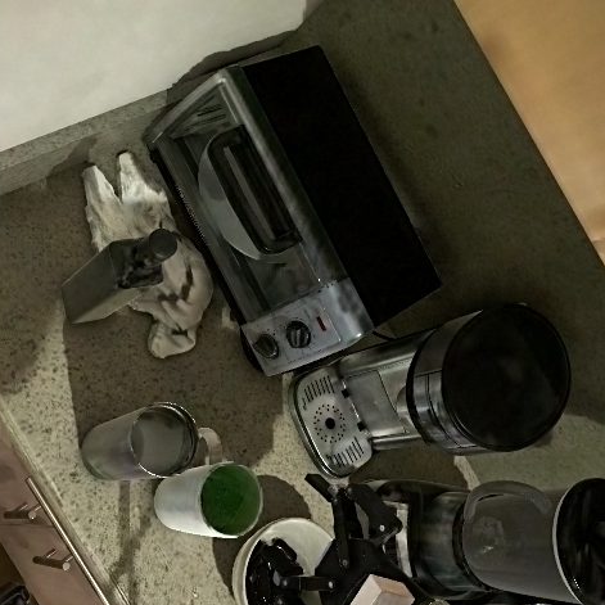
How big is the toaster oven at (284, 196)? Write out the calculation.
True span ≈ 37.6 cm
Opposite edges: (219, 70), (359, 340)
Apparent span = sqrt((359 - 219)^2 + (340 - 70)^2) = 304 px
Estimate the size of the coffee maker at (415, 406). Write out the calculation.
True span ≈ 37.7 cm
Opposite edges: (303, 443), (568, 357)
Apparent span = sqrt((568 - 303)^2 + (443 - 357)^2) = 279 px
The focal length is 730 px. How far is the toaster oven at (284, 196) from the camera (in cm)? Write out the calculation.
Distance = focal length * true span / apparent span = 730 * 37.6 / 304 = 90.3 cm
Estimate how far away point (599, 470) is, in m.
1.03
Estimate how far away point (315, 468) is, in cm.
107.3
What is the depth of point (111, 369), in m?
0.96
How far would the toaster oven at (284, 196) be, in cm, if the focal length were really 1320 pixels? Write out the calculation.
Distance = focal length * true span / apparent span = 1320 * 37.6 / 304 = 163.3 cm
